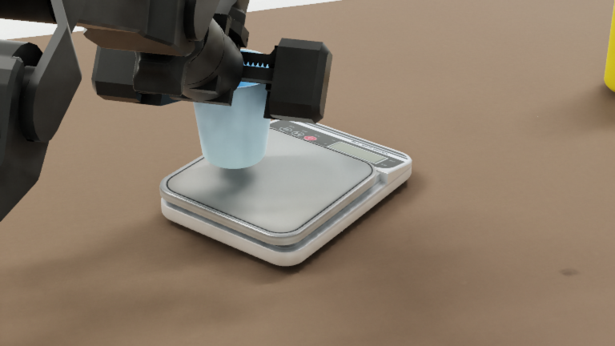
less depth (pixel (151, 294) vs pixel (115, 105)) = pixel (151, 294)
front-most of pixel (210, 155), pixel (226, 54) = pixel (226, 54)
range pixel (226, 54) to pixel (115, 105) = 38 cm
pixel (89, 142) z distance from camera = 123 cm
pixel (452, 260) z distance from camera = 106 cm
